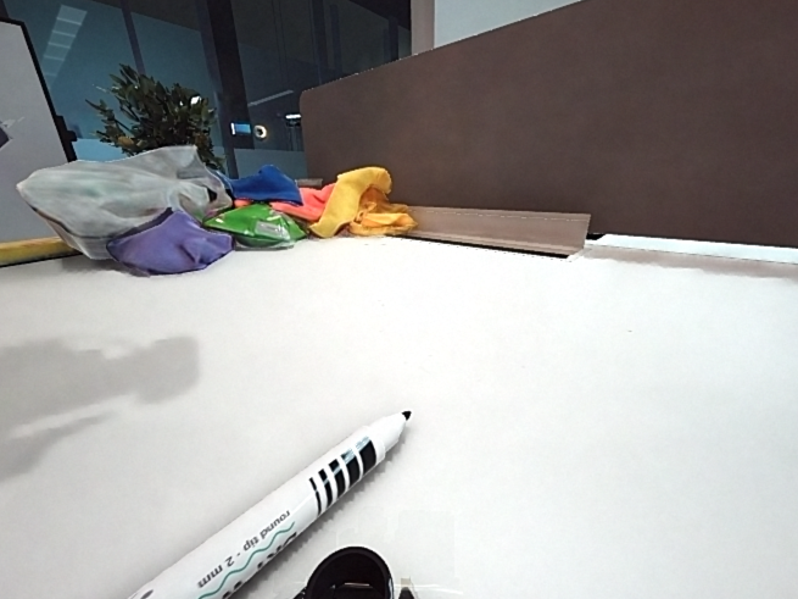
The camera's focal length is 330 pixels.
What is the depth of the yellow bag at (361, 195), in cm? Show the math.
True size ≈ 14.1 cm
Endpoints: (360, 168), (363, 236)
Size in the image = √((363 − 360)² + (236 − 168)²) = 68 px
Depth = focal length × true size ÷ size in the image = 330 × 14.1 ÷ 68 = 68.4 cm
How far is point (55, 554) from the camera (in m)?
0.10
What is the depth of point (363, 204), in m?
0.69
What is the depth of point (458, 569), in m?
0.09
